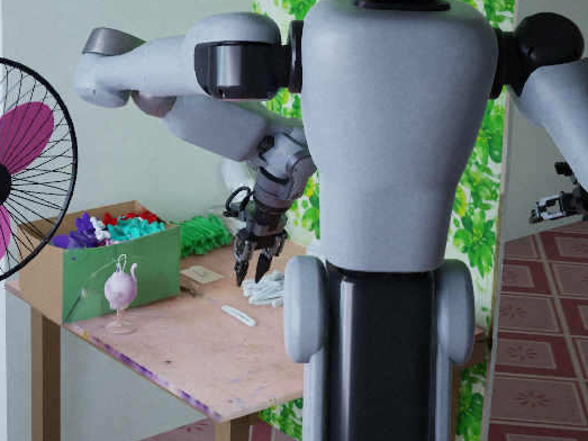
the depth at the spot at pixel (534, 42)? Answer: Somewhere near 2.29 m.
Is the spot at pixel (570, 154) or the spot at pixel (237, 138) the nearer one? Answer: Going with the spot at pixel (570, 154).
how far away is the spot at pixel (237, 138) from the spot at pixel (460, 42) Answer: They're about 0.58 m apart.
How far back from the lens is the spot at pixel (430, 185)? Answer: Roughly 2.29 m from the viewpoint.
